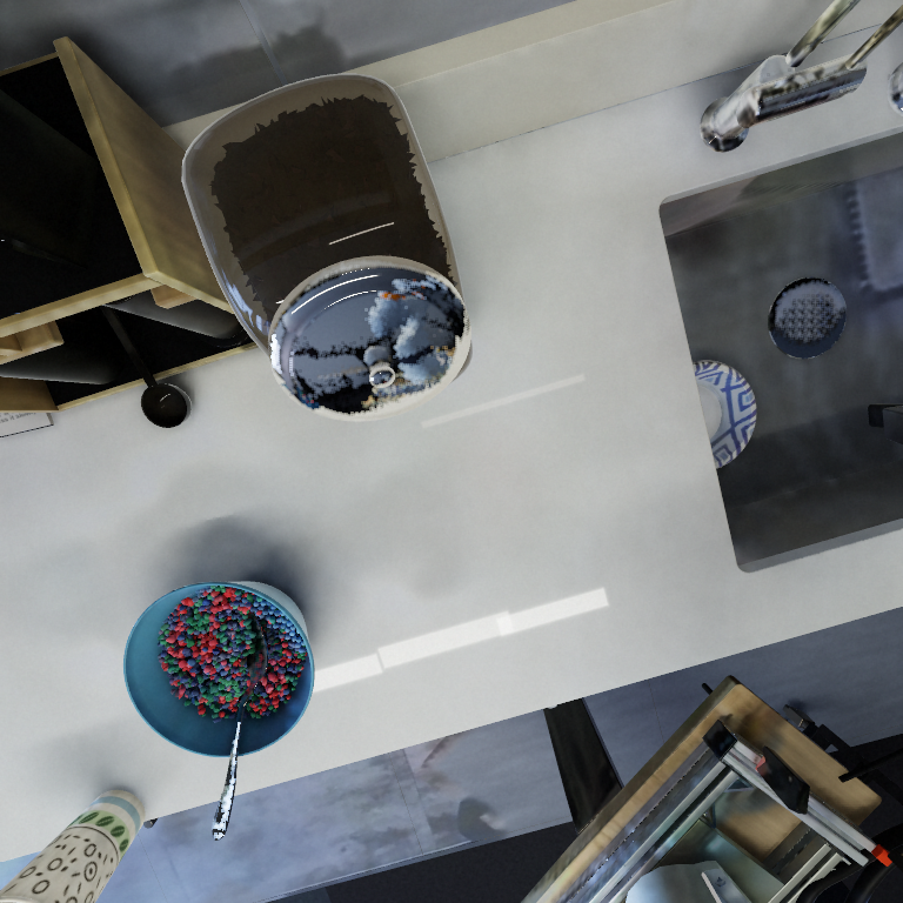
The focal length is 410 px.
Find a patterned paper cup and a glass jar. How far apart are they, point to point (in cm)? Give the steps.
Patterned paper cup: at (111, 815), depth ~ 43.7 cm
Glass jar: at (306, 155), depth ~ 21.2 cm
Gap across the image ~ 61.6 cm
Depth gap = 43.7 - 21.2 = 22.5 cm
Total distance = sqrt(gap across the image**2 + depth gap**2) = sqrt(61.6**2 + 22.5**2) = 65.6 cm
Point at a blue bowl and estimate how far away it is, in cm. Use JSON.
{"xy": [193, 733], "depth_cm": 39.9}
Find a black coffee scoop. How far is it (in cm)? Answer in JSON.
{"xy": [162, 396], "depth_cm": 41.0}
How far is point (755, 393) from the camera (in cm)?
59.2
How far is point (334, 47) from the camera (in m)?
0.269
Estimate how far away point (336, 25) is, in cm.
25.5
